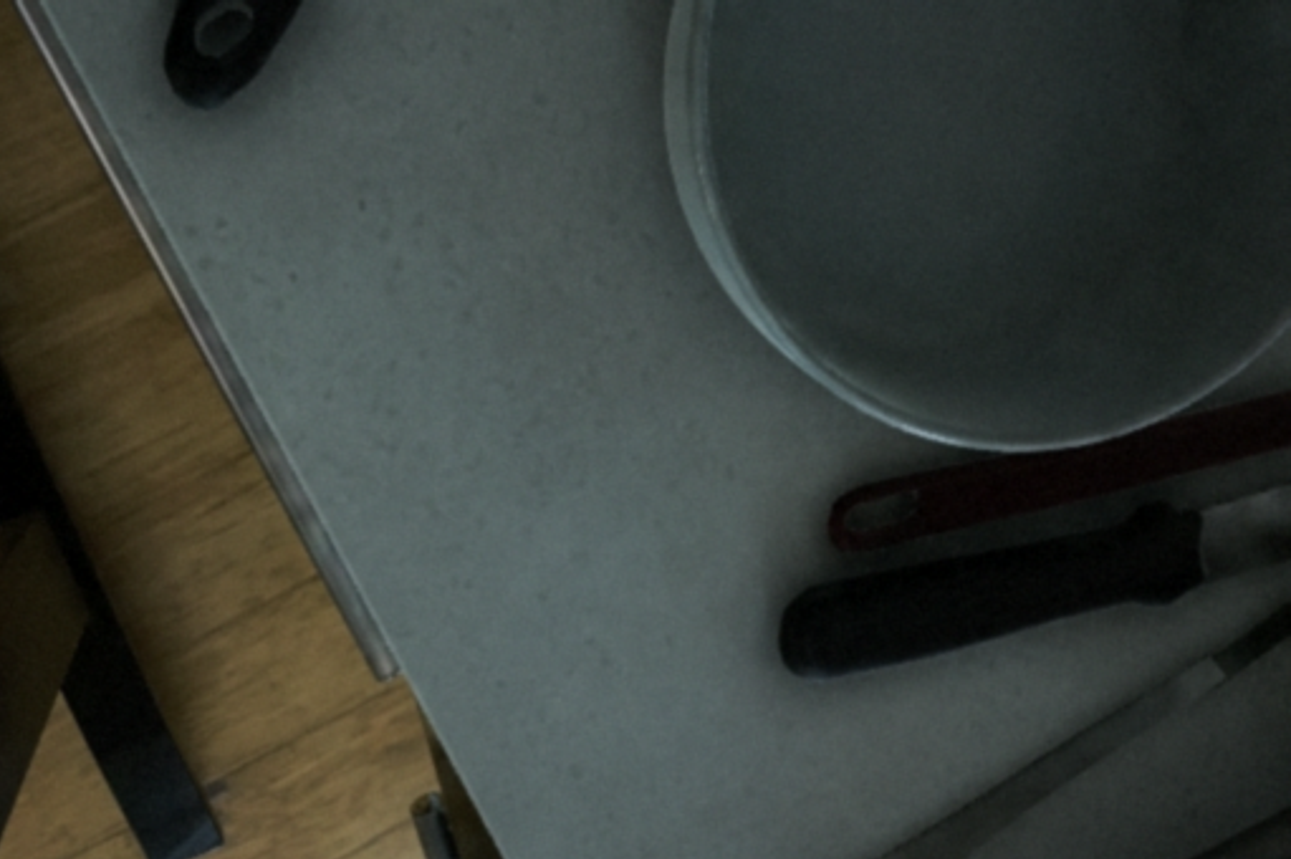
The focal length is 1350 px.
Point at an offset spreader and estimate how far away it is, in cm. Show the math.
Pixel: (1254, 531)
Opposite edges: (1028, 540), (1048, 623)
Size in the image = √((1048 − 1028)² + (623 − 540)²) = 85 px
True size ≈ 2.5 cm
Distance = focal length × true size / size in the image = 1350 × 2.5 / 85 = 39.7 cm
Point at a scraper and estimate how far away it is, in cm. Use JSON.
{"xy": [1229, 433], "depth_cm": 40.4}
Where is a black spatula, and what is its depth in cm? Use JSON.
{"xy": [180, 46], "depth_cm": 32.6}
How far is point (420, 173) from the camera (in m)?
0.360
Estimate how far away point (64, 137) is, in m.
1.188
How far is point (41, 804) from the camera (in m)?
1.318
